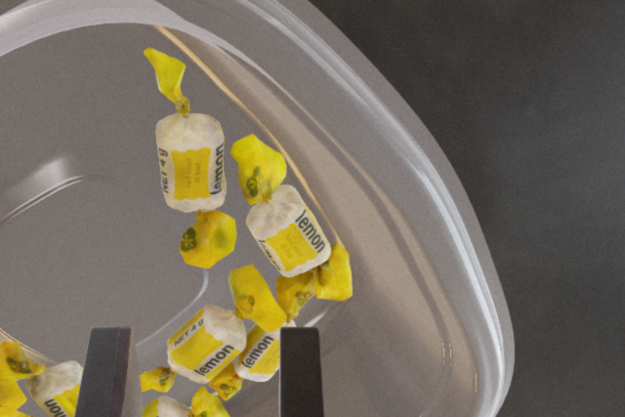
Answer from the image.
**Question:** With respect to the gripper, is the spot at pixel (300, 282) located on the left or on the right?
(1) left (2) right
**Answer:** 2

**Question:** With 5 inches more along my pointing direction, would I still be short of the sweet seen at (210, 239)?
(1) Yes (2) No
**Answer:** 2

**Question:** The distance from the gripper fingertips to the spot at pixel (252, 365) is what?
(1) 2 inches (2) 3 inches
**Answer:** 2

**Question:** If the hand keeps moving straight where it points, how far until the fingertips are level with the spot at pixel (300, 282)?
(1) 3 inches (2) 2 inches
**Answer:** 1

